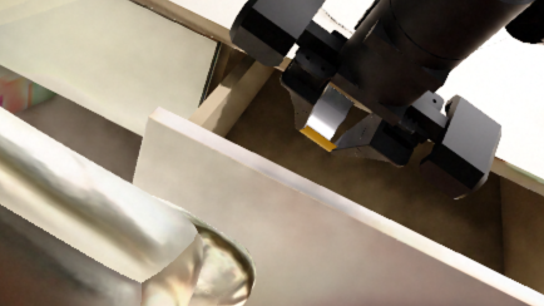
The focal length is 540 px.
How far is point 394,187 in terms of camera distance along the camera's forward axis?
61.0 centimetres

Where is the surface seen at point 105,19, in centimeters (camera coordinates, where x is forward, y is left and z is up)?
(52.0, 16.1, 13.0)

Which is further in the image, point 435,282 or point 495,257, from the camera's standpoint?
point 495,257

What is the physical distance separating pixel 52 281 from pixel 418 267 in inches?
9.51

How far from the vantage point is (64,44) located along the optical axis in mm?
553

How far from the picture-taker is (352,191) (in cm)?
58.1

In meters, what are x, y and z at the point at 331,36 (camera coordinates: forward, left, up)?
(0.342, -0.038, 0.074)

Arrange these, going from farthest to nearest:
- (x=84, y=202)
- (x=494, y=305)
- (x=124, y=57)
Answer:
(x=124, y=57) > (x=494, y=305) > (x=84, y=202)

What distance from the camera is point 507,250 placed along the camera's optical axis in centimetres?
58.1

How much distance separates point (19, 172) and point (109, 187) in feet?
0.146

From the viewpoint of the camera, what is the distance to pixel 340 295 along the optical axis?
423 millimetres

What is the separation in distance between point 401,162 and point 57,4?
377 millimetres

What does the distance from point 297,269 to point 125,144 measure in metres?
0.387

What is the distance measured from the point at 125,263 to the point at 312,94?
161mm

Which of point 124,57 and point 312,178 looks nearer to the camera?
point 124,57

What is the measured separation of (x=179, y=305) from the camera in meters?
0.304

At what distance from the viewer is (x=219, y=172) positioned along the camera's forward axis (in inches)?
15.47

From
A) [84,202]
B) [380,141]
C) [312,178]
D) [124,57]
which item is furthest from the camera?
[312,178]

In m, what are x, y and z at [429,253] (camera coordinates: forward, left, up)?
(0.375, -0.109, -0.070)

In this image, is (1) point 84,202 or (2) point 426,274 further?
(2) point 426,274

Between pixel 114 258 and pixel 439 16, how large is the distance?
0.640 ft

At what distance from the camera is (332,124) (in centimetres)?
45.9

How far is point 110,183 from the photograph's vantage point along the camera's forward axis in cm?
28.8
